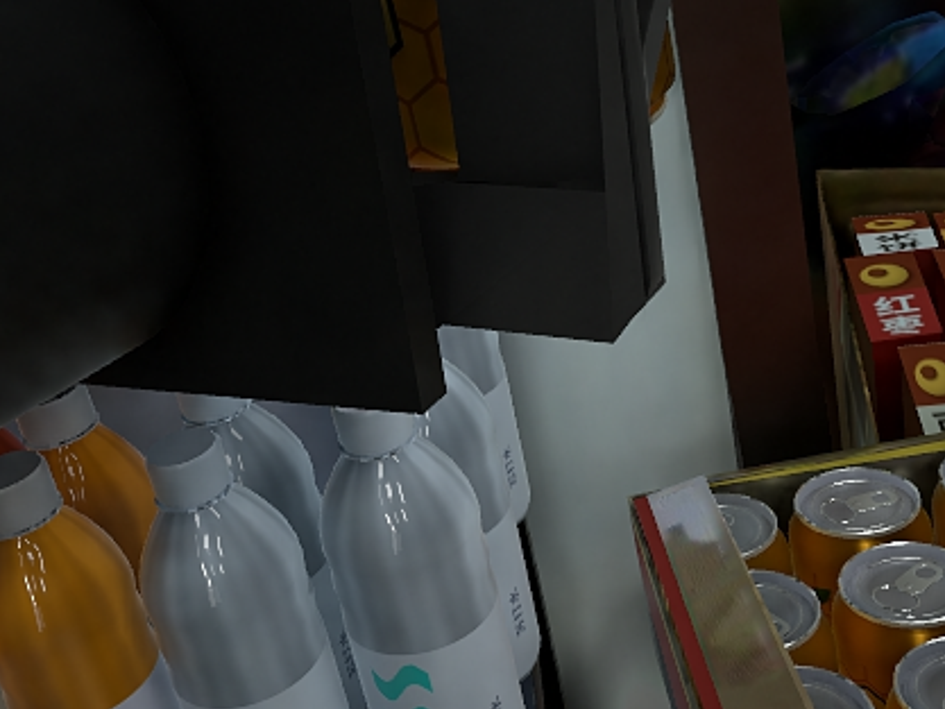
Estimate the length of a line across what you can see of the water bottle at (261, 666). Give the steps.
True size ~ 6.4 cm
Endpoints: (174, 693), (330, 646)
Apparent size = sqrt((330 - 174)**2 + (693 - 646)**2) = 163 px
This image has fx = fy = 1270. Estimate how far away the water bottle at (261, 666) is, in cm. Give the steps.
Distance = focal length * true size / apparent size = 1270 * 6.4 / 163 = 49.9 cm
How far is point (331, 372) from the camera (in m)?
0.145
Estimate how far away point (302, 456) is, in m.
0.562
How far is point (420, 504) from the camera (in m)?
0.487
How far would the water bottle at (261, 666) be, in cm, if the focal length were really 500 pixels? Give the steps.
Distance = focal length * true size / apparent size = 500 * 6.4 / 163 = 19.6 cm
